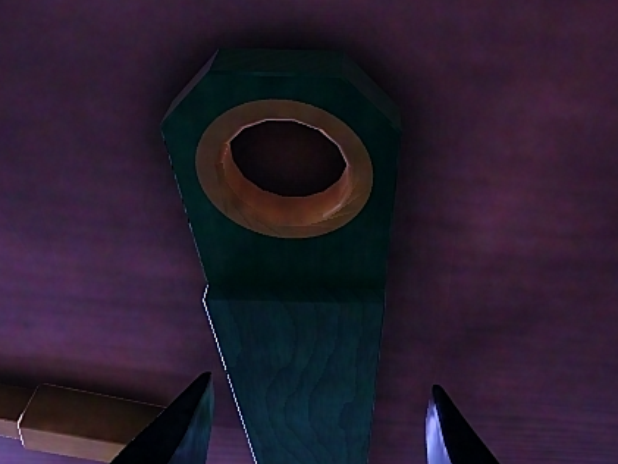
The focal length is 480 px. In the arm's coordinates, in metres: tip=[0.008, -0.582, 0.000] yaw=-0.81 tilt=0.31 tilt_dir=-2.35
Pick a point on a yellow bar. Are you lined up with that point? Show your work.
Yellow bar: at (99, 414)
Going straight down, the gripper lands at: (327, 369)
Offset right in the picture ≈ -0.055 m
Offset up in the picture ≈ -0.014 m
Picture right, in the arm's axes = (cos(yaw), sin(yaw)) = (cos(-0.81), sin(-0.81)) = (0.689, -0.724)
Picture up, in the arm's axes = (-sin(yaw), cos(yaw)) = (0.724, 0.689)
Move = offset right × picture right + offset up × picture up = -0.055 × (0.689, -0.724) + (-0.014) × (0.724, 0.689) = (-0.048, 0.030) m
Target = tip + move = (0.008, -0.582) + (-0.048, 0.030) = (-0.040, -0.552) m
Length of the move = √((-0.048)² + 0.030²) = 0.057 m
Lined up (within 0.02 m)? 0.057 ≥ 0.02, so no
